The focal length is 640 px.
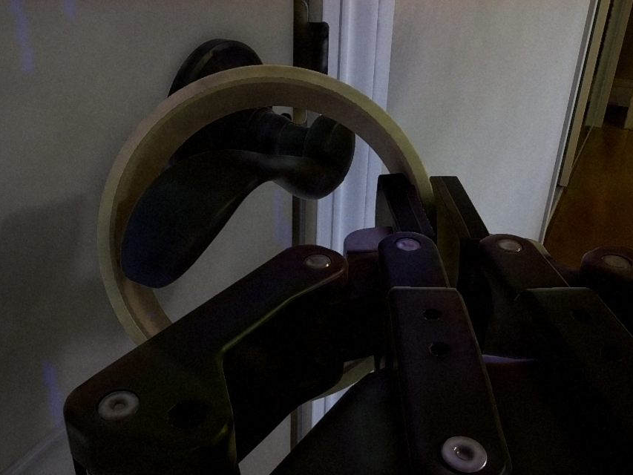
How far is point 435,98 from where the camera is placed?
49.9cm

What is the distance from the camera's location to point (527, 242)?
128 millimetres

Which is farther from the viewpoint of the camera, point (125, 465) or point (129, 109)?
point (129, 109)

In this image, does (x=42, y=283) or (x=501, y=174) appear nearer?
(x=42, y=283)

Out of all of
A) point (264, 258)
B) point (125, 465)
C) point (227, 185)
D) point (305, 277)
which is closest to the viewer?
point (125, 465)

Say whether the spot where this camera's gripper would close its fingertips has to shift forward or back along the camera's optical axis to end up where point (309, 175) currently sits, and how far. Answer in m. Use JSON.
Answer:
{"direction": "forward", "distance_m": 0.025}

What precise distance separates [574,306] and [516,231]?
1.169 meters

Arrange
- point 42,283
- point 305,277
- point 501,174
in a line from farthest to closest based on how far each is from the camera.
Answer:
point 501,174, point 42,283, point 305,277

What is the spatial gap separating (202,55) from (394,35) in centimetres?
19.7

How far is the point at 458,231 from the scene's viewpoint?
13.8 centimetres

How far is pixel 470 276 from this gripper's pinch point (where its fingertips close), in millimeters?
41

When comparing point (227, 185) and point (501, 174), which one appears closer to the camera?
point (227, 185)

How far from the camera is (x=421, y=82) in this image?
456 mm

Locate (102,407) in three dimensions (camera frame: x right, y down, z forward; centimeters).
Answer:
(-2.9, 2.3, 8.5)

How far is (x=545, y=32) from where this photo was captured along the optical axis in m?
0.936

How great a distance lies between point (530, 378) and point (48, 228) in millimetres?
139

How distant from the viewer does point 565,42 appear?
1195 millimetres

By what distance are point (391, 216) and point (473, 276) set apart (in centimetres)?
2.5

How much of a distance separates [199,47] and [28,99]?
74 millimetres

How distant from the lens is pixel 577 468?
0.080 metres

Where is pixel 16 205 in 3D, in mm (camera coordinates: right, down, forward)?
(-80, -9, 168)

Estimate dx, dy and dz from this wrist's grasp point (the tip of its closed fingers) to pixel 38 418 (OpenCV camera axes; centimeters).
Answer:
(-11.2, 6.2, 2.2)

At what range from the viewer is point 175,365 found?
9.3 centimetres

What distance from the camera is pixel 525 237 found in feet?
4.537

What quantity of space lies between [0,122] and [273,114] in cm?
9.8

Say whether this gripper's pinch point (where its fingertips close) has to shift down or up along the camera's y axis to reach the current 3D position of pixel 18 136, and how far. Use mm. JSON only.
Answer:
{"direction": "up", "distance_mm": 20}

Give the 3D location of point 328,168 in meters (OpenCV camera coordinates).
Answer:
(0.004, -0.023, 0.216)
